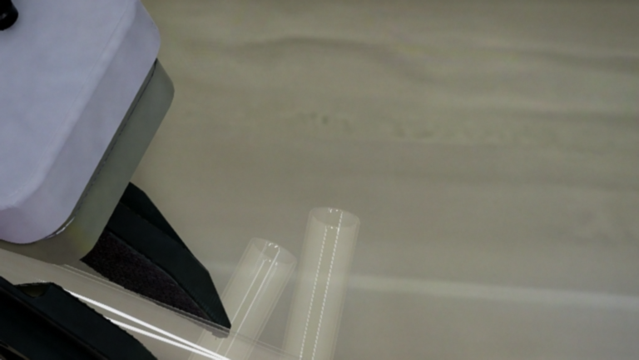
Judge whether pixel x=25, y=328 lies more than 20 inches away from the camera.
Nope.
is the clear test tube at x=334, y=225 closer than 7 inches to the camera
Nope.
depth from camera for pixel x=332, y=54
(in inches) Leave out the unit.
17.6
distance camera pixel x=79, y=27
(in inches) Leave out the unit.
9.5
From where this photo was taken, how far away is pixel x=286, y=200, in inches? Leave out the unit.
16.8
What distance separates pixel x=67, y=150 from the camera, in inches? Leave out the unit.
9.2
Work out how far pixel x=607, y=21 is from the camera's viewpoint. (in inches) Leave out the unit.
18.0
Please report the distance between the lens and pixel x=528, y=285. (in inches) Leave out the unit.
16.5
